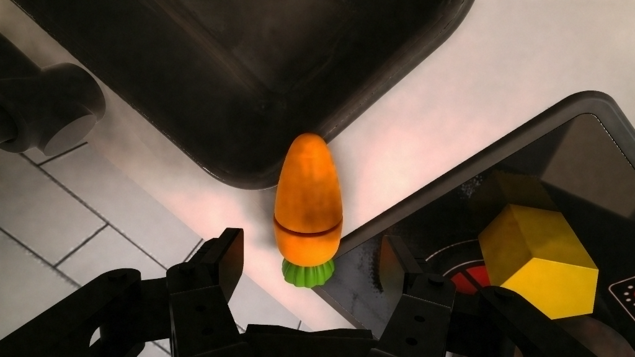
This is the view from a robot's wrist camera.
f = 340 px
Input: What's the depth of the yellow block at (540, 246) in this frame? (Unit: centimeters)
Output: Measured from the camera, the yellow block at (540, 246) is 14.4 cm away.
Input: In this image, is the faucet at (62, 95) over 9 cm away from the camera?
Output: Yes
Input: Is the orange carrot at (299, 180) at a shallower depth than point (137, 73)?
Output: Yes
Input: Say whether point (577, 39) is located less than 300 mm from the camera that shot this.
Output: Yes
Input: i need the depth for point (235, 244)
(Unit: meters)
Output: From the lens, point (235, 244) is about 0.136 m away.
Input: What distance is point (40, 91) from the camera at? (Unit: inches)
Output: The distance from the camera to point (40, 91) is 6.6 in.
